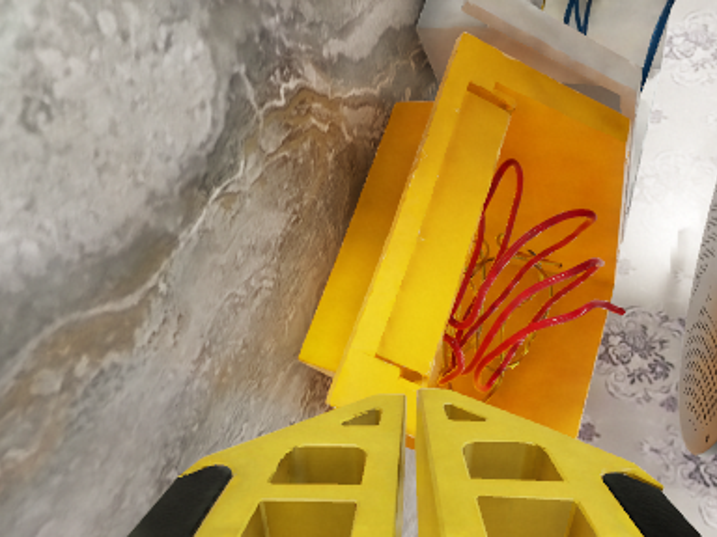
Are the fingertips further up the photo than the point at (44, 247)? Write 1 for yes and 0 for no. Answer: 0.
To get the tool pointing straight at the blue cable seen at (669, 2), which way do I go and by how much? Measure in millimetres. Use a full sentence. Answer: Depth aside, aligning with the blue cable seen at (669, 2) needs a move of 95 mm to the right and 51 mm up.
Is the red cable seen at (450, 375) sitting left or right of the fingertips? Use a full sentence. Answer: Relative to my fingers, the red cable seen at (450, 375) is on my right.
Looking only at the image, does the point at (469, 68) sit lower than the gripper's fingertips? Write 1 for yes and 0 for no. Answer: 0.
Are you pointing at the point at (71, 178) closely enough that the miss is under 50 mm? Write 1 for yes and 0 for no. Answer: 0
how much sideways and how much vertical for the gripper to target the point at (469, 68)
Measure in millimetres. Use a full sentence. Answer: In the wrist camera view, aligning the jaws with the point at (469, 68) takes a move of 17 mm to the right and 37 mm up.
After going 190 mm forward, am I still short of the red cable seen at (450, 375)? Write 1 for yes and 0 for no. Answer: 0
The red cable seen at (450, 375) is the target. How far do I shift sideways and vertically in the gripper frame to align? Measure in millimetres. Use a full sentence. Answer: The sideways and vertical offset from the gripper's axis to the red cable seen at (450, 375) is 17 mm to the right and 72 mm down.
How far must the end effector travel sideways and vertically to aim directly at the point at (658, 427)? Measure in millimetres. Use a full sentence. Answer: To center the point at (658, 427) on the tool axis, the gripper moves 162 mm to the right and 197 mm down.
